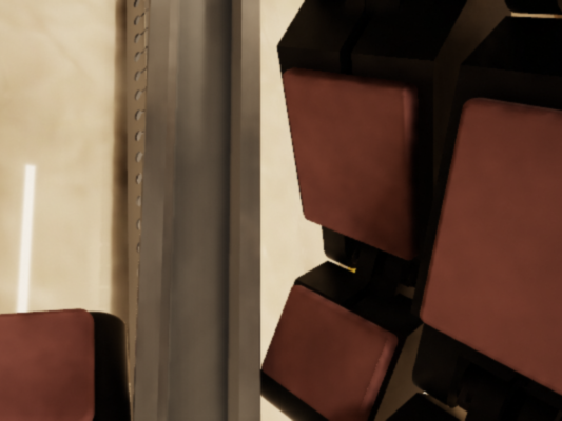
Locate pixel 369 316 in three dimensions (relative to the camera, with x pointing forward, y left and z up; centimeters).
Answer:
(9.1, -1.6, -1.9)

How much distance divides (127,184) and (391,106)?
197 millimetres

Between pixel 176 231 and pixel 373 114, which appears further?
pixel 176 231

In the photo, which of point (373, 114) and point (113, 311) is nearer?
point (373, 114)

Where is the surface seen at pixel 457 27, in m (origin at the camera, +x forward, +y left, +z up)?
(0.066, -0.023, 0.023)

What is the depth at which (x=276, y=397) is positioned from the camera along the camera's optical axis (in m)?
0.100

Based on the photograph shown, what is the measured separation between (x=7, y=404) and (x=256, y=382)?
43mm

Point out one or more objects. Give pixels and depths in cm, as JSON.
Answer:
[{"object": "long grey trunking cover", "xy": [223, 251], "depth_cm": 10.5}]

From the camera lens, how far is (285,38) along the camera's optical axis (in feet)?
0.268

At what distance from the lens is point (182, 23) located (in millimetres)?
111

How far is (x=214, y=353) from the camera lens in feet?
0.334

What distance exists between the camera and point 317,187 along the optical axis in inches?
3.49

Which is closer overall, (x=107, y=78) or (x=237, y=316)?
(x=237, y=316)

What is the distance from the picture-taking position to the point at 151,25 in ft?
0.333

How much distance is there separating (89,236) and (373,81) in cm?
18.5

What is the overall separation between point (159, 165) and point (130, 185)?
14.5 cm

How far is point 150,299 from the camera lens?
93 mm

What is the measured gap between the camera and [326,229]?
105 millimetres
